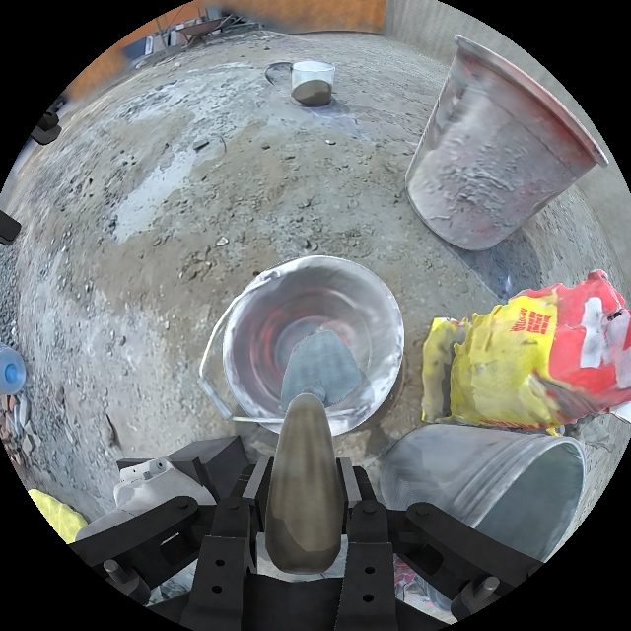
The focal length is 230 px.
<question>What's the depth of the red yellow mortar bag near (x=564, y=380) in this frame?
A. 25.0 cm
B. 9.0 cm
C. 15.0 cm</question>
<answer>C.</answer>
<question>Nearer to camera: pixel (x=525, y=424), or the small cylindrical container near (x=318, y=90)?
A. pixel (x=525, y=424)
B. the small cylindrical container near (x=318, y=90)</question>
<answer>A.</answer>
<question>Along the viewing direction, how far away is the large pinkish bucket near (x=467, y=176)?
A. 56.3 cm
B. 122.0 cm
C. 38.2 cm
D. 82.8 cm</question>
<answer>C.</answer>
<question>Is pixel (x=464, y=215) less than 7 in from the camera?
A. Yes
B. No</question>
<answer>B.</answer>
